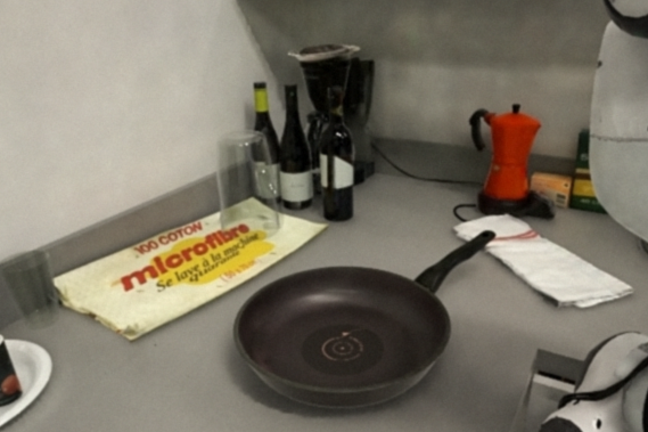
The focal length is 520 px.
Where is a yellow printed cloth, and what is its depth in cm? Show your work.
Position in the image: (193, 270)
Endpoints: (83, 314), (307, 220)
Span in pixels = √((307 − 83)² + (314 − 220)²) = 243 px
True span ≈ 51.2 cm
Depth = focal length × true span / span in pixels = 520 × 51.2 / 243 = 109.6 cm
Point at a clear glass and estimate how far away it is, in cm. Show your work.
Position in the image: (30, 277)
Endpoints: (21, 251), (36, 329)
Span in pixels = √((36 − 21)² + (329 − 251)²) = 79 px
True span ≈ 12.9 cm
Depth = focal length × true span / span in pixels = 520 × 12.9 / 79 = 84.9 cm
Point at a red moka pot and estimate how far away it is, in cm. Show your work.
Position in the image: (508, 131)
Endpoints: (503, 114), (515, 199)
Span in pixels = √((515 − 503)² + (199 − 114)²) = 86 px
True span ≈ 19.2 cm
Depth = focal length × true span / span in pixels = 520 × 19.2 / 86 = 116.1 cm
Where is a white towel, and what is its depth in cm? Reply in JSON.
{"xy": [547, 271], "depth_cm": 97.1}
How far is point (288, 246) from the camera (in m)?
1.099
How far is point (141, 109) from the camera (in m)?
1.046
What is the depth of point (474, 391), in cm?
70.6
